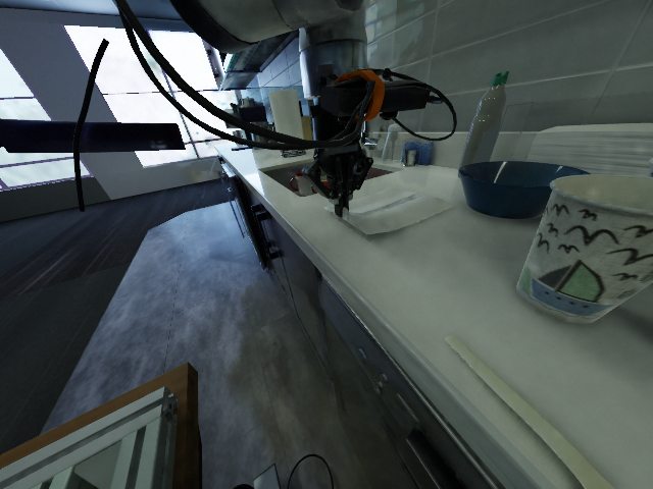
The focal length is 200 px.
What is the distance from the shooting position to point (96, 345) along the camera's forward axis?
3.958 feet

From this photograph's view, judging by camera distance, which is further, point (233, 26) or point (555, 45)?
point (555, 45)

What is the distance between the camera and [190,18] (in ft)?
0.589

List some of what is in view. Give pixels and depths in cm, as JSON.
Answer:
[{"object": "paper cup", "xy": [609, 234], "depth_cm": 13.5}, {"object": "paper towel roll", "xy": [290, 114], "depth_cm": 107.9}, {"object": "folded paper towel", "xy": [414, 208], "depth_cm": 40.0}, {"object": "soap dispenser", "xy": [391, 152], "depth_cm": 76.0}]

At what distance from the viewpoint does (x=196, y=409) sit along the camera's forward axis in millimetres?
284

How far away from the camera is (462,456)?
15.4cm

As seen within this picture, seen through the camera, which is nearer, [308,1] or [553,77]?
[308,1]

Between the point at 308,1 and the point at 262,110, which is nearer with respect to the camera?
the point at 308,1

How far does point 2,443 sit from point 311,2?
188.3cm

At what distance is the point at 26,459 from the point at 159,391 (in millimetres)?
118

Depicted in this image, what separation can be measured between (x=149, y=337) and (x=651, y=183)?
1.840 meters

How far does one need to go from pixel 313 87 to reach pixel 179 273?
2.045 meters

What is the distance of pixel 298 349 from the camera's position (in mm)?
1063

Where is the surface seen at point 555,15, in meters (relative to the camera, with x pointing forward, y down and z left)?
(0.397, -0.464, -0.464)

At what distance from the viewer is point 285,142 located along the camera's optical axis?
0.115 m

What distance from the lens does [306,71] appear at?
24.4 cm

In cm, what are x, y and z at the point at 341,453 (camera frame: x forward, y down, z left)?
(72.0, 77.2, -5.4)

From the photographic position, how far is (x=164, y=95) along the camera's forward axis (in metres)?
0.128
